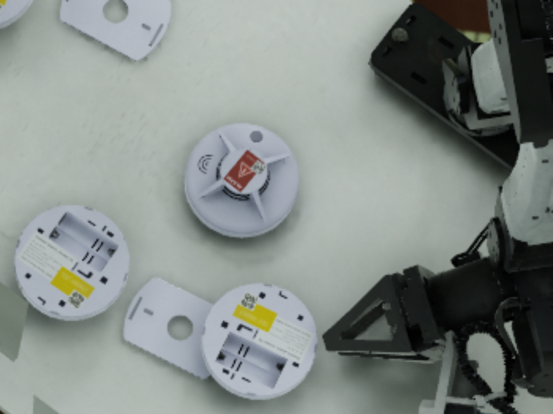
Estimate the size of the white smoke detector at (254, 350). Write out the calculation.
True size ≈ 9.9 cm
Opposite edges: (233, 393), (285, 289)
Apparent size = √((285 − 233)² + (393 − 289)²) = 116 px
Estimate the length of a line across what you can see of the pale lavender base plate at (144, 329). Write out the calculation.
True size ≈ 6.1 cm
Opposite edges: (160, 358), (192, 294)
Apparent size = √((192 − 160)² + (358 − 294)²) = 72 px
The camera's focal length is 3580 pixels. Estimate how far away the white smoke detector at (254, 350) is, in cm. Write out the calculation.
Depth = focal length × true size / apparent size = 3580 × 9.9 / 116 = 305.5 cm
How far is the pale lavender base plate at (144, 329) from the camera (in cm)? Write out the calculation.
Depth = focal length × true size / apparent size = 3580 × 6.1 / 72 = 303.3 cm
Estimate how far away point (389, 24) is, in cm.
308.6
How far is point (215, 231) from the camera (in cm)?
304.8
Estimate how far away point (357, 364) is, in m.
3.03
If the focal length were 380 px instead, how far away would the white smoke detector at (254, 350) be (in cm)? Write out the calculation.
Depth = focal length × true size / apparent size = 380 × 9.9 / 116 = 32.4 cm
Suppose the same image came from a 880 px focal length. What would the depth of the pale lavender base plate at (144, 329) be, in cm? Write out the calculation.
Depth = focal length × true size / apparent size = 880 × 6.1 / 72 = 74.6 cm
